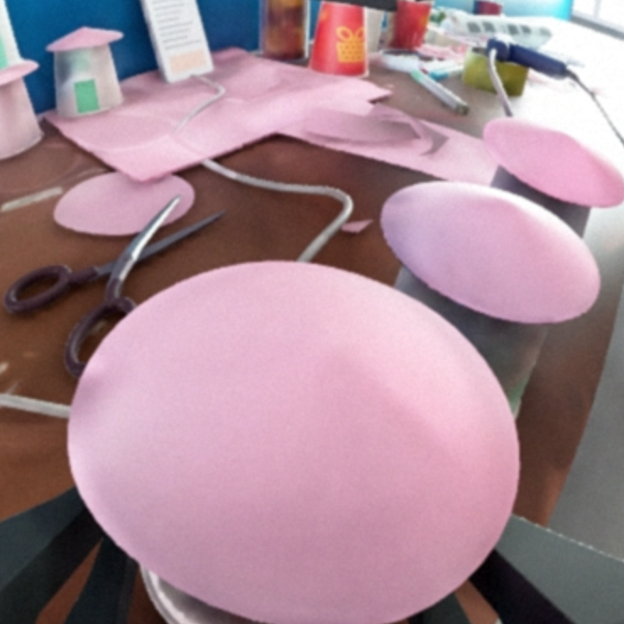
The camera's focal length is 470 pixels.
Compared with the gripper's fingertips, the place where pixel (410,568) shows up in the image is lower.
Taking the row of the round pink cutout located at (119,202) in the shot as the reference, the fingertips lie below it.
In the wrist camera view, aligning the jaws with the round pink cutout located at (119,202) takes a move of 10 centimeters to the left and 4 centimeters up.
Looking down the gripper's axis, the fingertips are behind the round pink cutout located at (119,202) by 20 centimeters.
